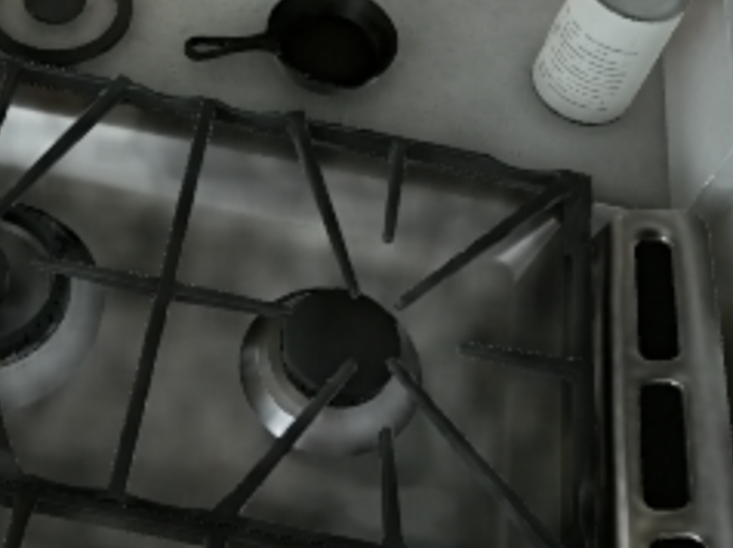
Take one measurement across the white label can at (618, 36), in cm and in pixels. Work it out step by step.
Actual size ≈ 7.3 cm
Opposite edges: (560, 7), (659, 56)
Size in the image = √((659 − 560)² + (56 − 7)²) = 110 px
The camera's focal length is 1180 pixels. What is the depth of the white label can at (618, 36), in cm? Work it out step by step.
Distance = focal length × actual size / size in the image = 1180 × 7.3 / 110 = 78.3 cm
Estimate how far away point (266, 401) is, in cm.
72.0
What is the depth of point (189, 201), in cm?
71.5
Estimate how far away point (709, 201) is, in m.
0.77
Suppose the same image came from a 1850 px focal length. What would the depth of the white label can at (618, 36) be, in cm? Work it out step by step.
Distance = focal length × actual size / size in the image = 1850 × 7.3 / 110 = 122.8 cm
